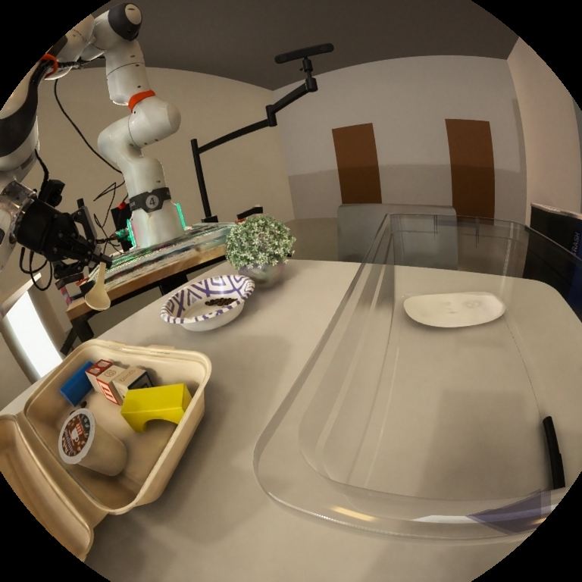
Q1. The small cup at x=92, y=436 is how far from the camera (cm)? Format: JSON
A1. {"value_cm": 10.1}

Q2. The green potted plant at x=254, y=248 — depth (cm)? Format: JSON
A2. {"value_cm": 34.9}

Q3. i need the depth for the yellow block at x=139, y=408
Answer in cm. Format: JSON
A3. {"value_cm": 14.8}

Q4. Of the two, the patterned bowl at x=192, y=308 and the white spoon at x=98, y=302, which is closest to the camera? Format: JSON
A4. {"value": "white spoon"}

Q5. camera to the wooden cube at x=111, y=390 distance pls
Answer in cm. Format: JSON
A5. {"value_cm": 17.5}

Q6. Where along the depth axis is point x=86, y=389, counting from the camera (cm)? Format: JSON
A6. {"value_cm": 19.2}

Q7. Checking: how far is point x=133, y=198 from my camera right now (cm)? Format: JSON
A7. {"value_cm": 47.1}

